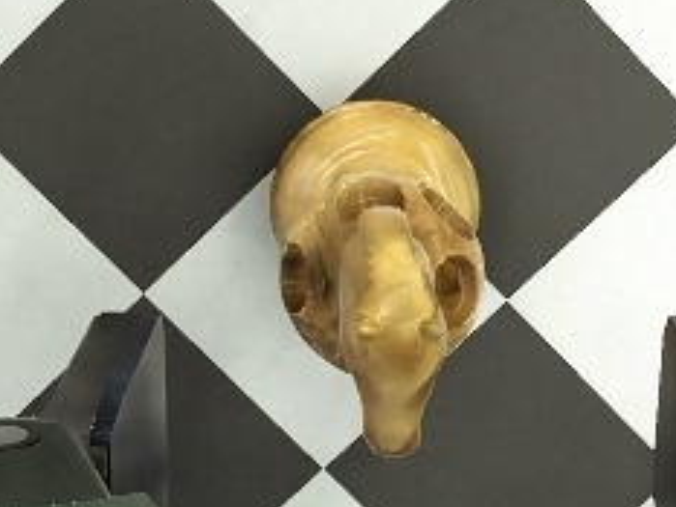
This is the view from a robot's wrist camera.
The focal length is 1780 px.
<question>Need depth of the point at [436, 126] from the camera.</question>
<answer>10.2 inches</answer>
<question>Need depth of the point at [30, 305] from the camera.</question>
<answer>10.7 inches</answer>
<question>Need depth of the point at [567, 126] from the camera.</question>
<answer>10.5 inches</answer>
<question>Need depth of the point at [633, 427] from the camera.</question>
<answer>10.9 inches</answer>
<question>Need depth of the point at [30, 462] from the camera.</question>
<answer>4.9 inches</answer>
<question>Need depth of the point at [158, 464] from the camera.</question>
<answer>6.6 inches</answer>
